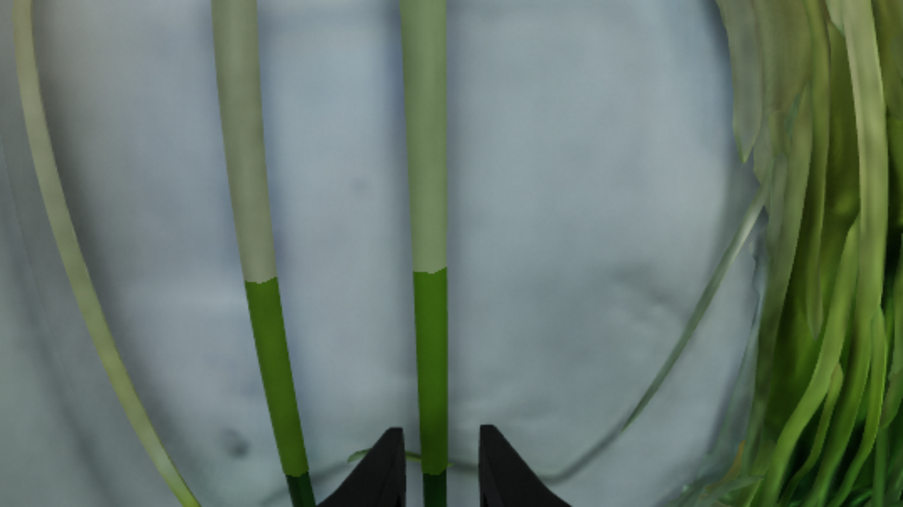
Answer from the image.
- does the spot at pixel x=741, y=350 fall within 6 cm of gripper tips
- no
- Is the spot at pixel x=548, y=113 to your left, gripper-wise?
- no
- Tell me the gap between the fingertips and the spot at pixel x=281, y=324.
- 4.3 cm
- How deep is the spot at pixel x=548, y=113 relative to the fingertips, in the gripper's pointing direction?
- 1.1 cm
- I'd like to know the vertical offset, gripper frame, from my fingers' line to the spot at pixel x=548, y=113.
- up by 6.9 cm
